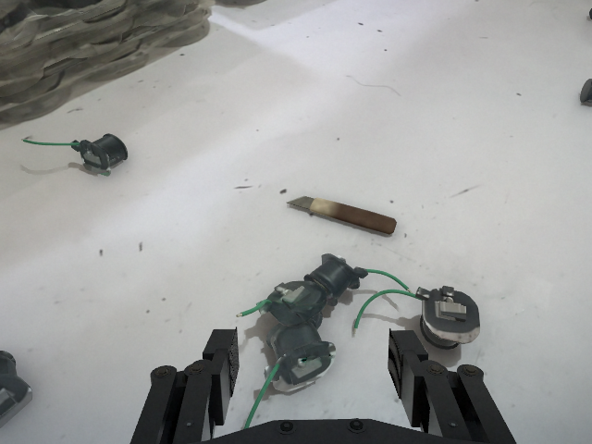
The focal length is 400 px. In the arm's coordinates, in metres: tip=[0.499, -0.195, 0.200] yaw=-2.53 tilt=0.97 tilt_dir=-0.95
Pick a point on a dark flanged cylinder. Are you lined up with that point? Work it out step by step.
Dark flanged cylinder: at (288, 299)
Going straight down, the gripper lands at: (309, 433)
Gap right in the picture ≈ -0.013 m
Gap up in the picture ≈ 0.074 m
Picture right, in the arm's axes = (cos(yaw), sin(yaw)) = (cos(-2.53), sin(-2.53)) = (-0.819, -0.574)
Picture up, in the arm's axes = (-sin(yaw), cos(yaw)) = (0.574, -0.819)
Move = gap right × picture right + gap up × picture up = -0.013 × (-0.819, -0.574) + 0.074 × (0.574, -0.819) = (0.053, -0.053) m
Goal = tip + move = (0.499, -0.195) + (0.053, -0.053) = (0.552, -0.248) m
Distance to move = √(0.053² + (-0.053)²) = 0.075 m
Lined up (within 0.02 m)? 0.075 ≥ 0.02, so no
